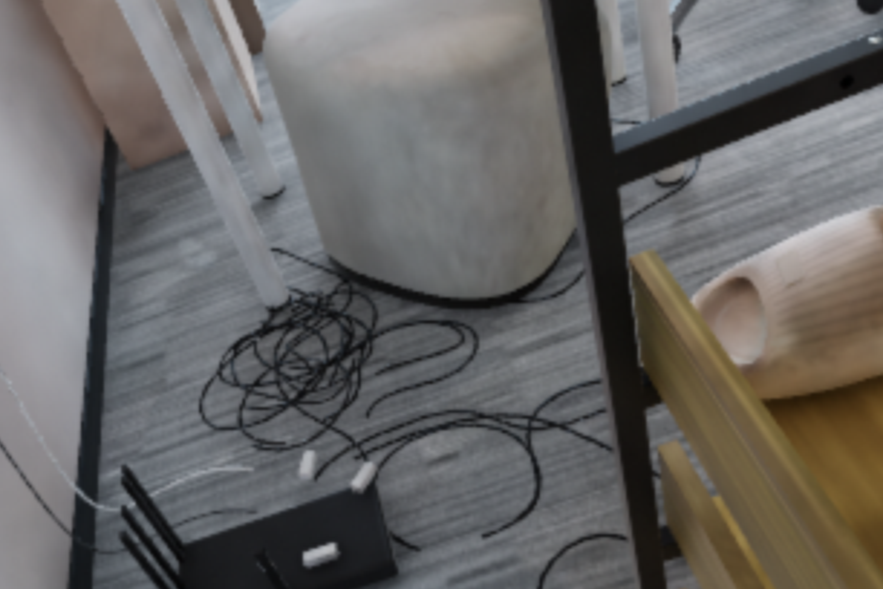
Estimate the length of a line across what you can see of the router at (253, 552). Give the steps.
Physical size ≈ 31.5 cm
Opposite edges: (132, 554), (394, 551)
Apparent size = √((394 − 132)² + (554 − 551)²) = 262 px
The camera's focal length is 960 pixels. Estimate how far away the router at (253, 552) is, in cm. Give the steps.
Depth = focal length × physical size ÷ apparent size = 960 × 31.5 ÷ 262 = 115.4 cm
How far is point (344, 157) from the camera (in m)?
1.399
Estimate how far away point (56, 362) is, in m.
1.511
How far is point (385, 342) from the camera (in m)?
1.519
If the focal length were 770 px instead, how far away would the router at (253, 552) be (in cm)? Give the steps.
Depth = focal length × physical size ÷ apparent size = 770 × 31.5 ÷ 262 = 92.6 cm
